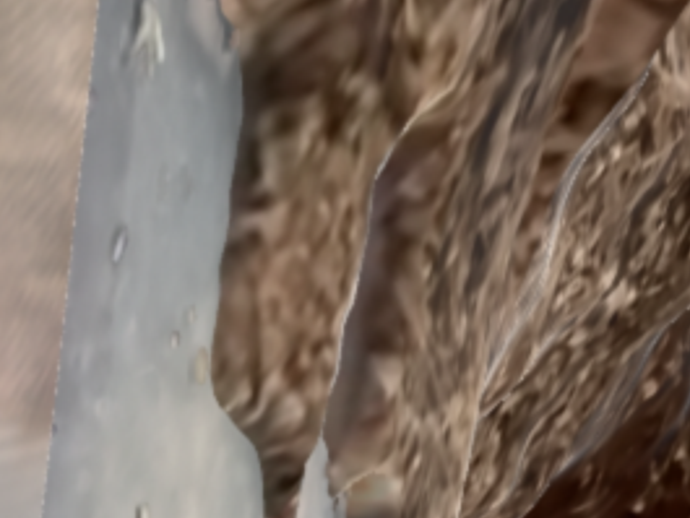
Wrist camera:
The actual distance between the surface at (274, 32) and the surface at (269, 394) is close to 6.0 centimeters.
The surface at (339, 449) lies at roughly 34.4 centimeters from the camera.
The surface at (615, 420) sits deeper in the scene than the surface at (274, 32), by 28.5 centimeters.
The depth at the surface at (545, 193) is 40.0 centimeters.
The surface at (615, 420) and the surface at (147, 154) are 33.2 centimeters apart.
